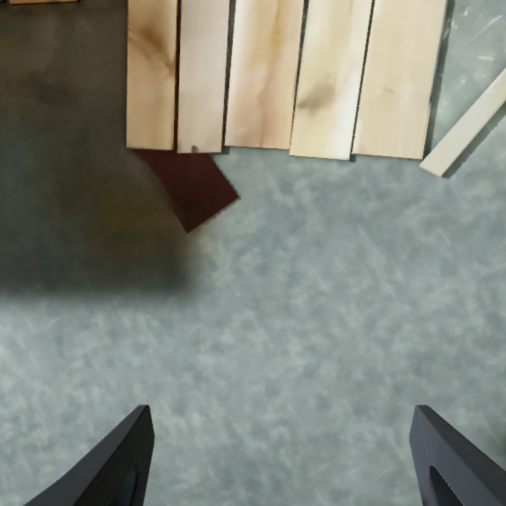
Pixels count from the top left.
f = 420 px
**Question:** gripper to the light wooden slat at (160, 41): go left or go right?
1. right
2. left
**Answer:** 2.

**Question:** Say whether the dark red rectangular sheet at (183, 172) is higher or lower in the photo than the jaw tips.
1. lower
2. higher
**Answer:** 2.

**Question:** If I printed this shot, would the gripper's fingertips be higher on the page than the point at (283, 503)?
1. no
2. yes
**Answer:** 2.

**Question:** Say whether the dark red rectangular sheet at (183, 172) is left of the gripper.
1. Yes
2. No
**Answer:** 1.

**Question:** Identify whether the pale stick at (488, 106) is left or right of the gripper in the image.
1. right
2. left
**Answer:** 1.

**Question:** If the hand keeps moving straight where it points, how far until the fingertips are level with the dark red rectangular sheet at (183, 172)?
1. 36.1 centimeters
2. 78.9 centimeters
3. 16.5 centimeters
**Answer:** 1.

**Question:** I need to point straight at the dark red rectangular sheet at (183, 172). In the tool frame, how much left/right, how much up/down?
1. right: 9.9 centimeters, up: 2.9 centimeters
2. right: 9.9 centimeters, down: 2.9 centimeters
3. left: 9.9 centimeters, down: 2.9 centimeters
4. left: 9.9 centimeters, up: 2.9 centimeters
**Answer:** 3.

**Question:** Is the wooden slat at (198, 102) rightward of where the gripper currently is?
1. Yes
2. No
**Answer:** 2.

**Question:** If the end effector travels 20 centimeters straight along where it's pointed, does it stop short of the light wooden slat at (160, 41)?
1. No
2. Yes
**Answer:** 2.

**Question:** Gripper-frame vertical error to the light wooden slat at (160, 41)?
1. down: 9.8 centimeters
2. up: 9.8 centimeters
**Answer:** 2.

